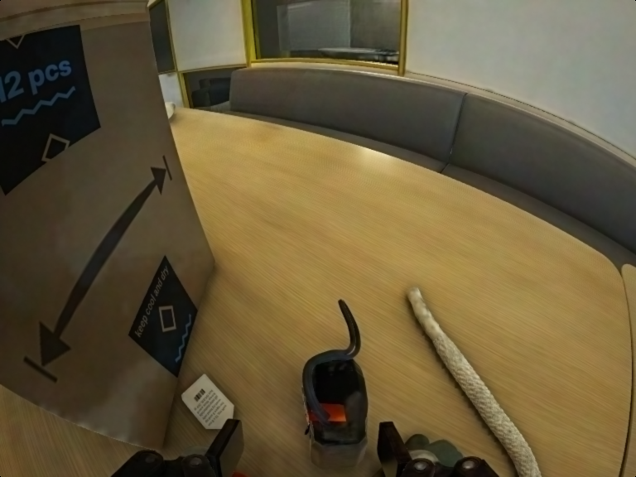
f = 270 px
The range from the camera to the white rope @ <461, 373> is 17.9 cm.
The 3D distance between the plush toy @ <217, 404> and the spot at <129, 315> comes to 9.6 cm.
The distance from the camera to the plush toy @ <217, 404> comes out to 17.4 cm.
